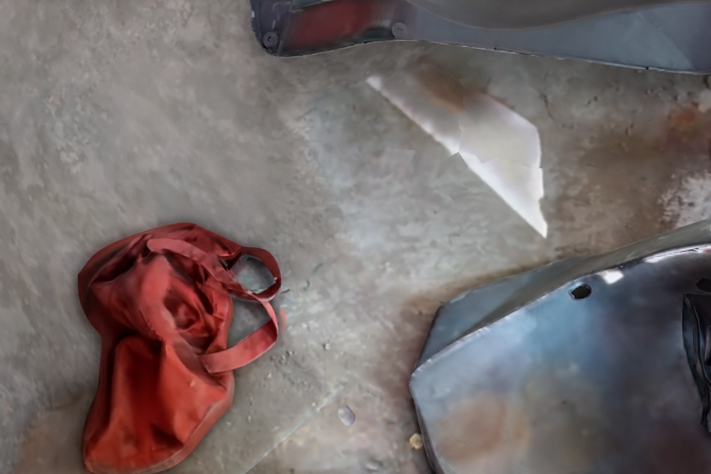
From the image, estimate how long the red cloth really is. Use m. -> In real life, the red cloth is about 0.24 m long.
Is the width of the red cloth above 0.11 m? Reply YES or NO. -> YES
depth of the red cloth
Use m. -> The camera sees the red cloth at a depth of 2.32 m.
